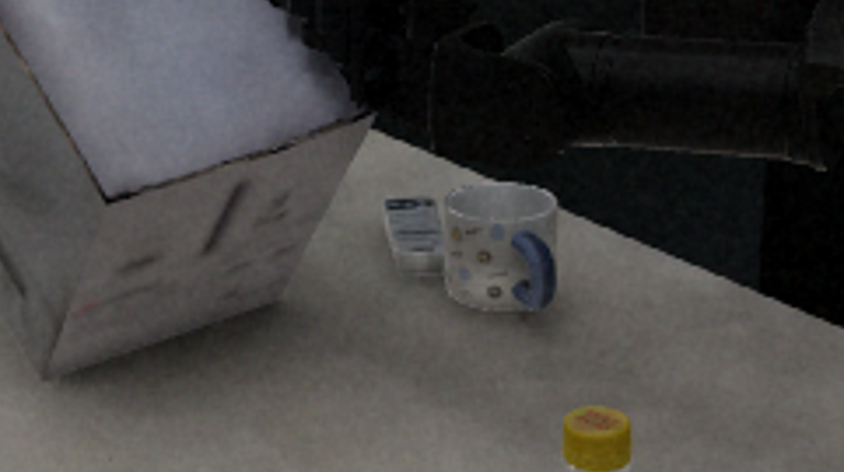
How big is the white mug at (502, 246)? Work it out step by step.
Actual size ≈ 9.1 cm
Edges: (444, 246), (555, 246)
Size in the image = 555 - 444 = 111 px
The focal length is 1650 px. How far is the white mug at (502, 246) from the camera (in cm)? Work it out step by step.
Distance = focal length * actual size / size in the image = 1650 * 9.1 / 111 = 135.3 cm
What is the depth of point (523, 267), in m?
1.345
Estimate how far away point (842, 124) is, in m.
1.073
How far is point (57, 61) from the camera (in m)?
1.176
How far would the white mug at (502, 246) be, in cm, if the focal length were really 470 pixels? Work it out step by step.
Distance = focal length * actual size / size in the image = 470 * 9.1 / 111 = 38.5 cm
